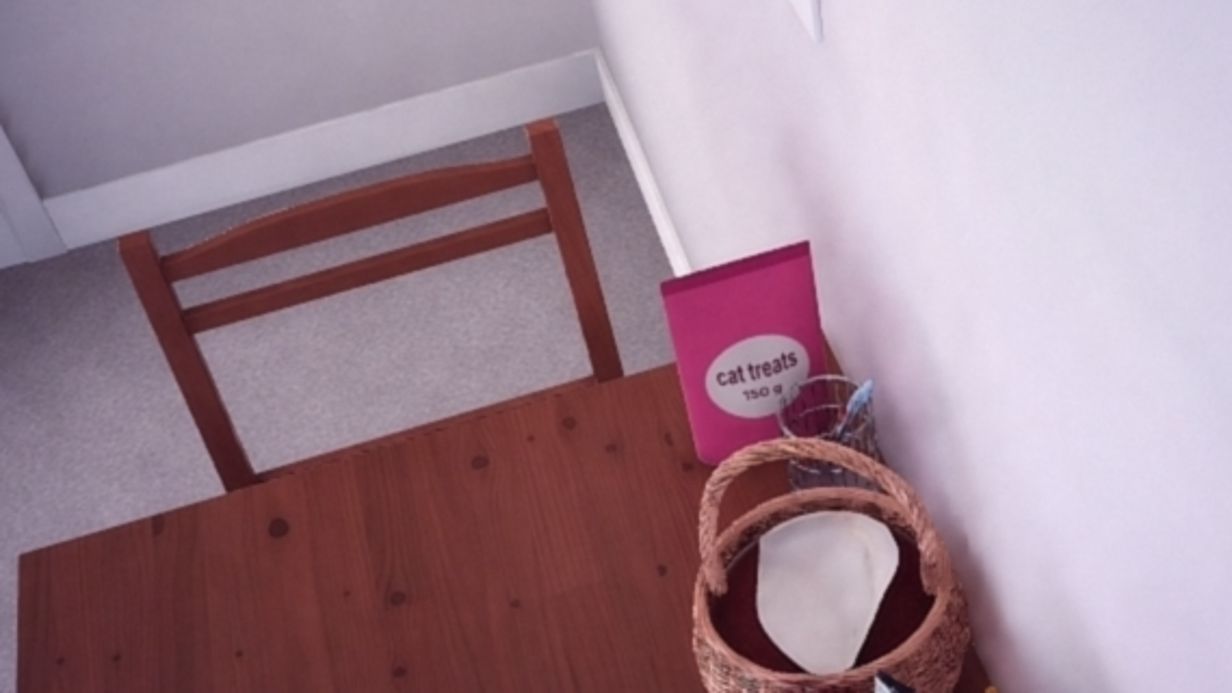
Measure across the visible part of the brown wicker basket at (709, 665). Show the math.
Physical size ~ 19.0 cm
Opposite edges: (695, 590), (958, 580)
Size in the image = sqrt((958 - 695)**2 + (590 - 580)**2) = 263 px
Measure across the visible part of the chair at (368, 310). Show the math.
Physical size ~ 40.7 cm
Opposite edges: (169, 365), (590, 249)
Size in the image = sqrt((590 - 169)**2 + (365 - 249)**2) = 437 px
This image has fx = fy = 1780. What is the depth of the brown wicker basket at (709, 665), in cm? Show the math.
Depth = focal length * physical size / size in the image = 1780 * 19.0 / 263 = 128.6 cm
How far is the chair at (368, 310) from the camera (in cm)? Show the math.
Depth = focal length * physical size / size in the image = 1780 * 40.7 / 437 = 165.8 cm
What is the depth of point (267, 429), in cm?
273.1
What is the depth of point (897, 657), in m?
1.22
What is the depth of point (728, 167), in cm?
196.8
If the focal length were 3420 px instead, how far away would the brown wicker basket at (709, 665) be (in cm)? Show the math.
Depth = focal length * physical size / size in the image = 3420 * 19.0 / 263 = 247.1 cm
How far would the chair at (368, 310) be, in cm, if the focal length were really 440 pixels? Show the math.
Depth = focal length * physical size / size in the image = 440 * 40.7 / 437 = 41.0 cm
